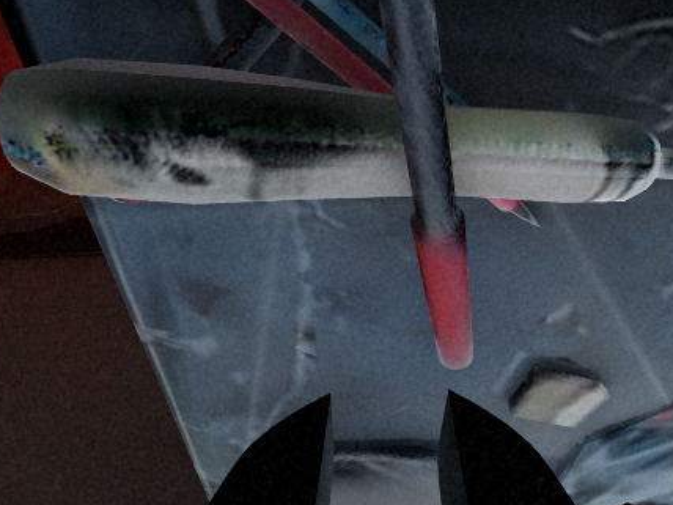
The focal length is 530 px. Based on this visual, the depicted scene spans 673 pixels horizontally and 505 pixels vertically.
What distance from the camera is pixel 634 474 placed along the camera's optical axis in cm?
28.7

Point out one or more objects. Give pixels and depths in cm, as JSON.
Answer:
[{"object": "electric screwdriver", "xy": [316, 139], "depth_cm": 12.7}]

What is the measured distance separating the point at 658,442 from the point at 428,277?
8.86 inches

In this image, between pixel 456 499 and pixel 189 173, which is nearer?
pixel 456 499

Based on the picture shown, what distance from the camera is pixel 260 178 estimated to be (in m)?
0.13

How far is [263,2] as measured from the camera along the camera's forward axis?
13.1 cm

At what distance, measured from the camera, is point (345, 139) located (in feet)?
0.42

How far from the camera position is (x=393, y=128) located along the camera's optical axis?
0.427ft

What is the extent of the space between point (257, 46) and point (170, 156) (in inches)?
1.70

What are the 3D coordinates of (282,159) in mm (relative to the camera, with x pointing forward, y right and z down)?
(127, -12, -22)

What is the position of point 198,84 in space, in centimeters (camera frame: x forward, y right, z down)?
(13.0, -3.2, -4.1)

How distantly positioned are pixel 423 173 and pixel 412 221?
1.9cm

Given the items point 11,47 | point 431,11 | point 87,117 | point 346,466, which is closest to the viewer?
point 431,11

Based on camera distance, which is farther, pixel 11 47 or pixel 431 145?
pixel 11 47

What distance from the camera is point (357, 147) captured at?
128mm

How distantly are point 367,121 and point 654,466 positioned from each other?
0.28 meters

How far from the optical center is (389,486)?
276mm

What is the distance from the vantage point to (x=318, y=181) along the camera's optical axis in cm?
13.2
